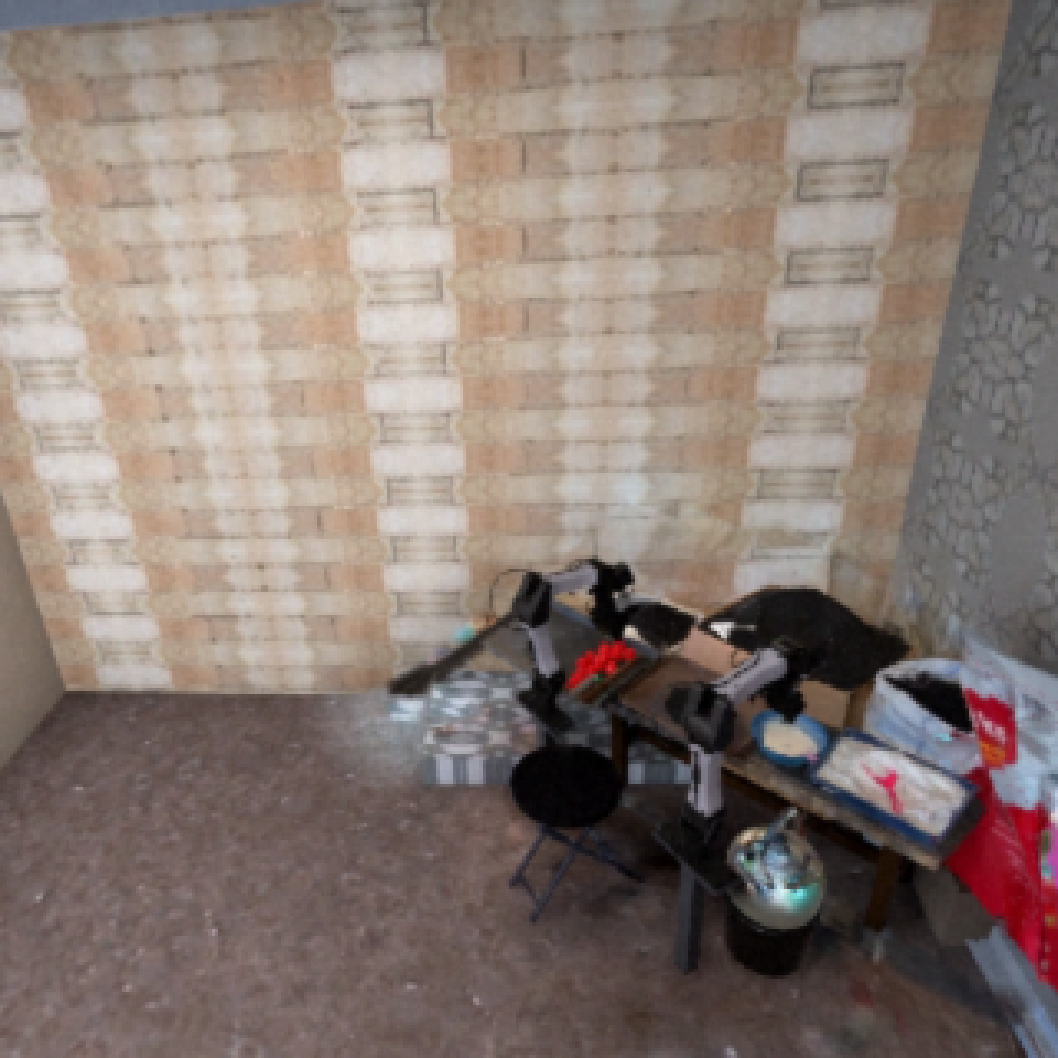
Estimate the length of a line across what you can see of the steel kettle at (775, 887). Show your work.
Physical size: about 22.8 cm
Edges: (775, 830), (775, 929)
Size in the image = 929 - 830 = 99 px
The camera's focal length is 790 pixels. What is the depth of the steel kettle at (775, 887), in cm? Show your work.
Depth = focal length * physical size / size in the image = 790 * 22.8 / 99 = 181.9 cm
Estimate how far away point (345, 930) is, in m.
2.232
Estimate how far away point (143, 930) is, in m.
2.281
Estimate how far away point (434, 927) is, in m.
2.218
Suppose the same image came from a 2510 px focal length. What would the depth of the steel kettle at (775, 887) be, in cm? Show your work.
Depth = focal length * physical size / size in the image = 2510 * 22.8 / 99 = 578.1 cm
